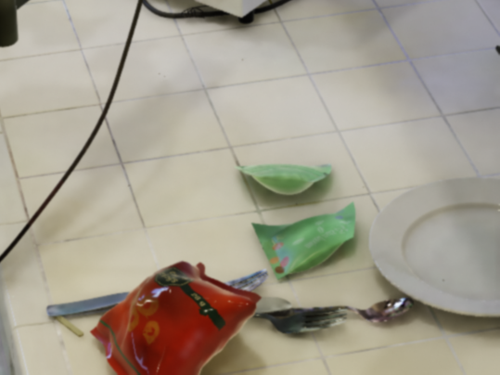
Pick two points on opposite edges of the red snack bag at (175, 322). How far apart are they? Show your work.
Actual span ~ 9.0 cm
Edge pixels: (137, 286), (212, 357)
Apparent span = sqrt((212 - 137)**2 + (357 - 286)**2) = 103 px
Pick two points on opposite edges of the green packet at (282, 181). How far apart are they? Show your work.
Actual span ~ 2.9 cm
Edge pixels: (282, 164), (282, 193)
Apparent span = 193 - 164 = 29 px
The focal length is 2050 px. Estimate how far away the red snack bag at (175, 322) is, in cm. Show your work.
Distance = focal length * actual span / apparent span = 2050 * 9.0 / 103 = 179.1 cm
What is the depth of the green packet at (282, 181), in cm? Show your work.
Distance = focal length * actual span / apparent span = 2050 * 2.9 / 29 = 205.0 cm
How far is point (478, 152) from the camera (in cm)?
204.2
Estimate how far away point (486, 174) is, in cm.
201.2
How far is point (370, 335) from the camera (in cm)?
181.1
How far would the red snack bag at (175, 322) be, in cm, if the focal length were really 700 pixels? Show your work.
Distance = focal length * actual span / apparent span = 700 * 9.0 / 103 = 61.2 cm
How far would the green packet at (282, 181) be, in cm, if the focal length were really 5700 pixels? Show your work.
Distance = focal length * actual span / apparent span = 5700 * 2.9 / 29 = 570.0 cm
